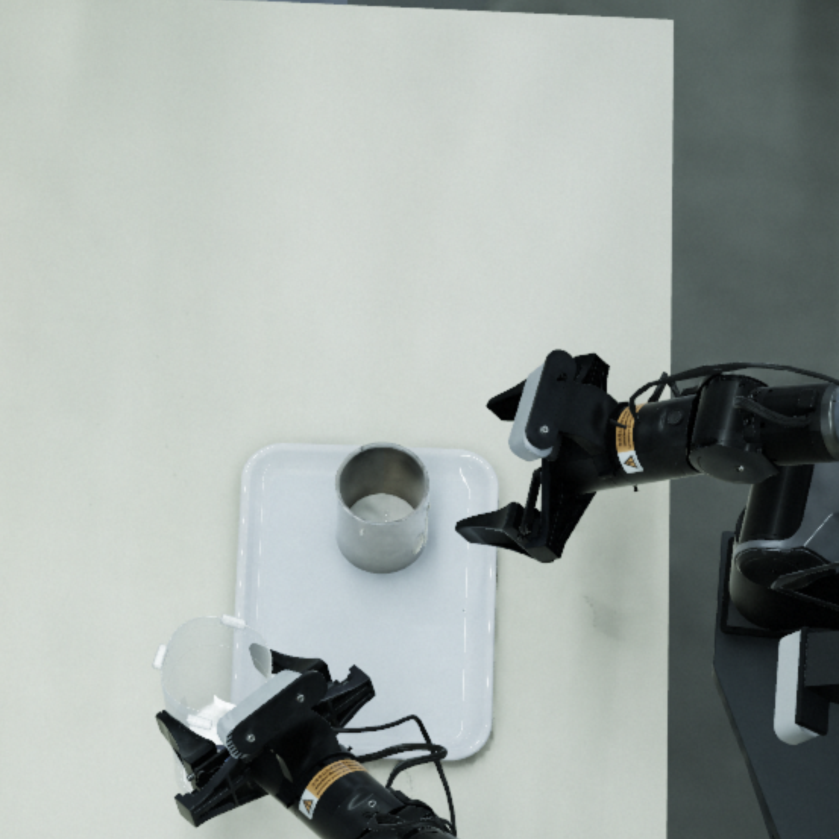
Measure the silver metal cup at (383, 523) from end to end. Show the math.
Physical size ≈ 10.3 cm
Endpoints: (383, 441), (383, 573)
Apparent size = 573 − 441 = 132 px
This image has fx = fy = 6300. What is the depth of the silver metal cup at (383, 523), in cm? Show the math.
Depth = focal length × physical size / apparent size = 6300 × 10.3 / 132 = 491.6 cm
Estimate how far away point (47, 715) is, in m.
4.692
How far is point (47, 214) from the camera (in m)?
4.894
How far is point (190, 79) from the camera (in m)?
4.949
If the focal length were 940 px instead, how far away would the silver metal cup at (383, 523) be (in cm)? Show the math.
Depth = focal length × physical size / apparent size = 940 × 10.3 / 132 = 73.3 cm
